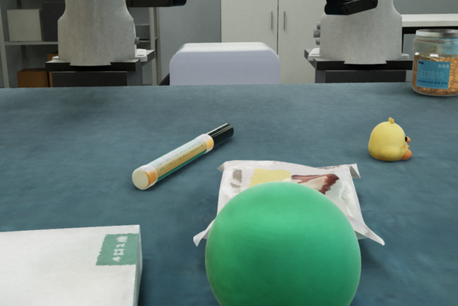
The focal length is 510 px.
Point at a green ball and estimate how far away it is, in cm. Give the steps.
Location: (256, 245)
Endpoints: (205, 246), (359, 246)
Span in the image = 359 - 205 = 154 px
Physical span: about 5.9 cm
Distance = focal length * physical span / span in the image = 510 * 5.9 / 154 = 19.5 cm
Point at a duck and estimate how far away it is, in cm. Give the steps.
Location: (391, 143)
Endpoints: (369, 141), (408, 137)
Span in the image = sqrt((408 - 369)^2 + (141 - 137)^2) = 39 px
Physical span: about 3.2 cm
Distance = focal length * physical span / span in the image = 510 * 3.2 / 39 = 41.8 cm
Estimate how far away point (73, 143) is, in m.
0.479
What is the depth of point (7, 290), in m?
0.201
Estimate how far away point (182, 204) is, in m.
0.337
